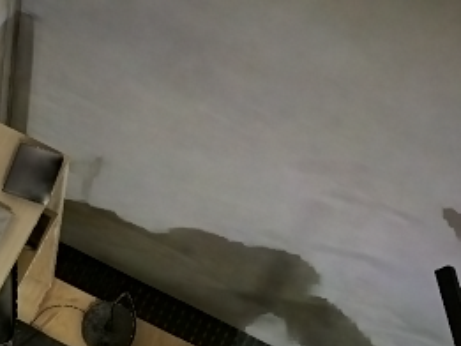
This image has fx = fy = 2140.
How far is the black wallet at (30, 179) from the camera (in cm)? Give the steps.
Real size ≈ 10.6 cm
Opposite edges: (24, 199), (41, 148)
Size in the image = sqrt((41 - 24)^2 + (199 - 148)^2) = 54 px
Depth = focal length * real size / size in the image = 2140 * 10.6 / 54 = 420.1 cm
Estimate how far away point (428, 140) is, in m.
4.058
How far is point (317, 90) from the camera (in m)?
4.094
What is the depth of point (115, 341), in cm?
469.2
